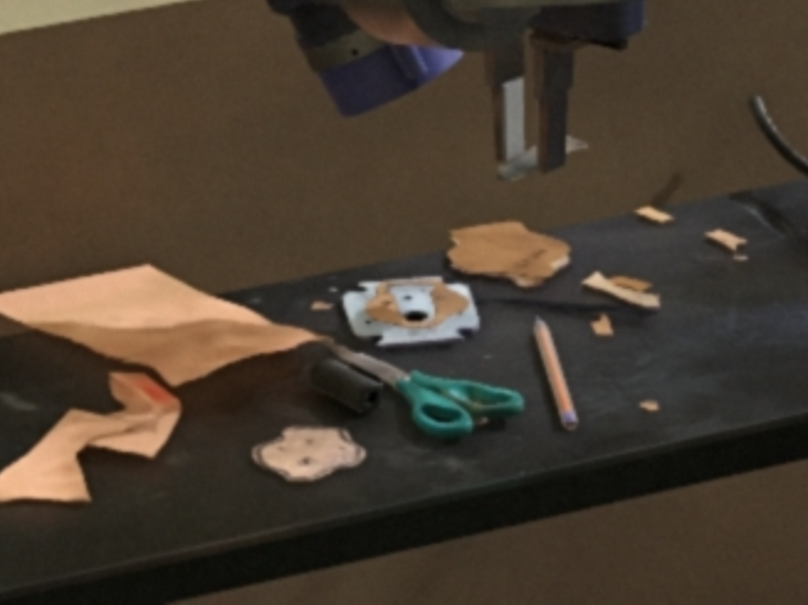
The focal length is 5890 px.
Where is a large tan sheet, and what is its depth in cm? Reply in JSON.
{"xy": [144, 302], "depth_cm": 358.4}
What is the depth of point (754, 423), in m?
3.382
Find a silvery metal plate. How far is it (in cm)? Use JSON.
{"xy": [470, 319], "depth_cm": 352.8}
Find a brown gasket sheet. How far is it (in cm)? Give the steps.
Location: (505, 253)
Endpoints: (457, 244), (568, 254)
Apparent size = √((568 − 457)² + (254 − 244)²) = 111 px
Real size ≈ 7.0 cm
Depth = focal length × real size / apparent size = 5890 × 7.0 / 111 = 371.4 cm
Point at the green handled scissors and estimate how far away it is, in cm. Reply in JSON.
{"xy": [448, 398], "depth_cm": 341.1}
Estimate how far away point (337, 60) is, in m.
3.109
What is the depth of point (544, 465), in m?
3.338
